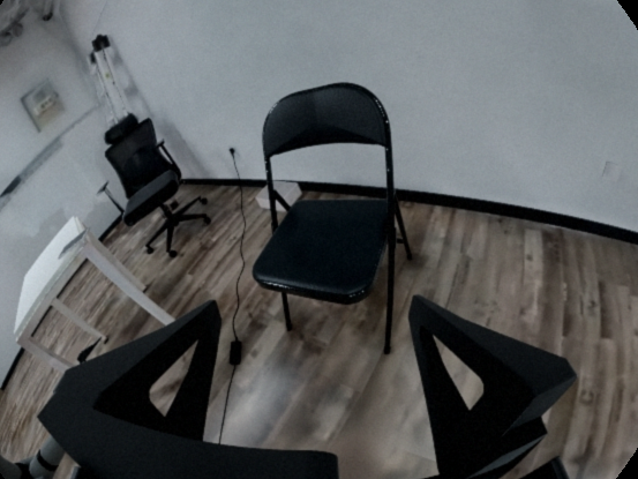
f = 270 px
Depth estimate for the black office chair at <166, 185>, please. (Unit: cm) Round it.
Depth: 160 cm.

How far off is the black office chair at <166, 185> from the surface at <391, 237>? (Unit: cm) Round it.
I get 155 cm.

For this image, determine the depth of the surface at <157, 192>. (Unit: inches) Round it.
The depth is 62 in.

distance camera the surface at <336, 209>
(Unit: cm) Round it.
Around 91 cm.

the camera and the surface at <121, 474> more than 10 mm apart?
Yes

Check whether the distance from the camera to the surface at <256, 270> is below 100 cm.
Yes

